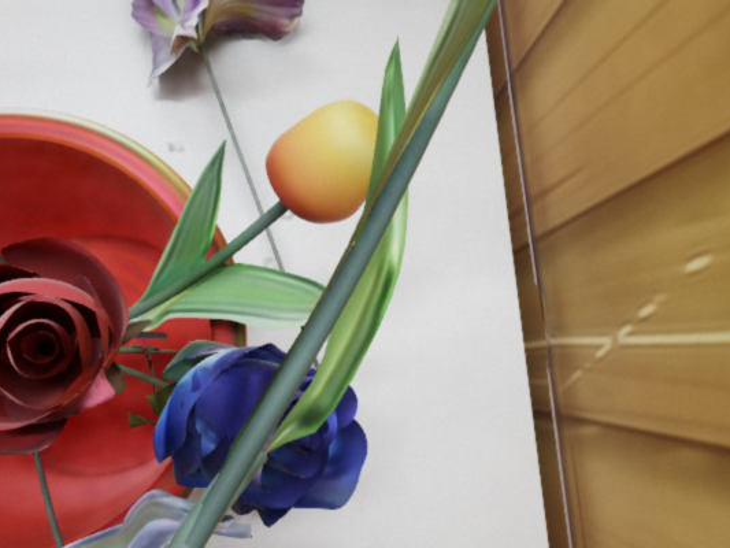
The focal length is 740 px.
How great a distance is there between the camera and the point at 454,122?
0.489 metres

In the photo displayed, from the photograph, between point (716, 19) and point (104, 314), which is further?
point (716, 19)

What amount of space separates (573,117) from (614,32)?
6.5 cm

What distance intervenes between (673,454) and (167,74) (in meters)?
0.369

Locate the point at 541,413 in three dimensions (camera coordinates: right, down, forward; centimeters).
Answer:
(12.3, 9.7, 51.5)

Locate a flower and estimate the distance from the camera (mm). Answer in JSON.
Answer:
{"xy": [374, 265], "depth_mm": 130}

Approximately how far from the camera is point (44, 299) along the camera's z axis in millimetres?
168

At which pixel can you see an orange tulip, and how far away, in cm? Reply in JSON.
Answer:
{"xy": [323, 182], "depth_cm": 23.3}

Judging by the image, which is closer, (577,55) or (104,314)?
(104,314)

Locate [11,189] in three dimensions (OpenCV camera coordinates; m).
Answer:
(-0.174, -0.041, 0.358)

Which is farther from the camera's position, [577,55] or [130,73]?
[130,73]

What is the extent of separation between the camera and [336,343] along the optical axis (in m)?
0.126

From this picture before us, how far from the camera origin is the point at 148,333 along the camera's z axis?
0.230m

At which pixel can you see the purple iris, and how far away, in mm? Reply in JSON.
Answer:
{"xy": [170, 36], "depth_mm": 435}

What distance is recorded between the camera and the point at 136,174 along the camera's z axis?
30.6 cm

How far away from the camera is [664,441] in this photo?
34.1 centimetres

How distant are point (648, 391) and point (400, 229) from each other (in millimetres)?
259

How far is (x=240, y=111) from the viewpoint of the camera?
0.477 meters

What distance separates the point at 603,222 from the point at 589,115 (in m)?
0.057

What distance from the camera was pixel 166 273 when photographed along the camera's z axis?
0.302 m
